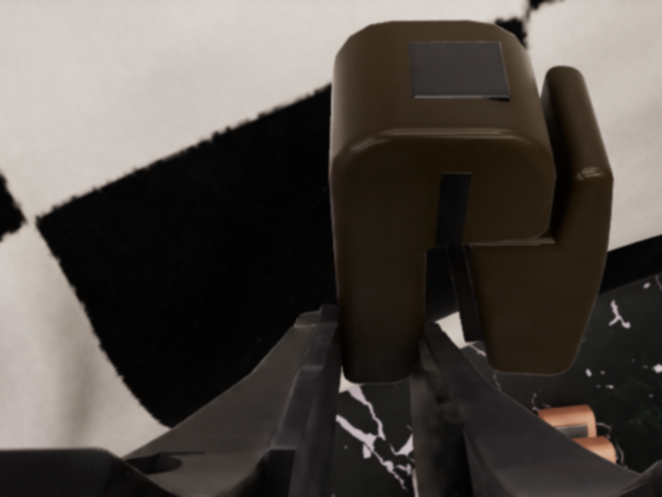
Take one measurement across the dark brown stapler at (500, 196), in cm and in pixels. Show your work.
Real size ≈ 3.9 cm
Endpoints: (331, 205), (612, 191)
Size in the image = √((612 - 331)² + (205 - 191)²) = 281 px
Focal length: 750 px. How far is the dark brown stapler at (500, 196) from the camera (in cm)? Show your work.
Distance = focal length × real size / size in the image = 750 × 3.9 / 281 = 10.4 cm
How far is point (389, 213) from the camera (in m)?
0.104
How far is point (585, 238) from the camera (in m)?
0.110
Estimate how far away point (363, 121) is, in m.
0.096
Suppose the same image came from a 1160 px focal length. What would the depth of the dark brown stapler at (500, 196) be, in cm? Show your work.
Distance = focal length × real size / size in the image = 1160 × 3.9 / 281 = 16.1 cm
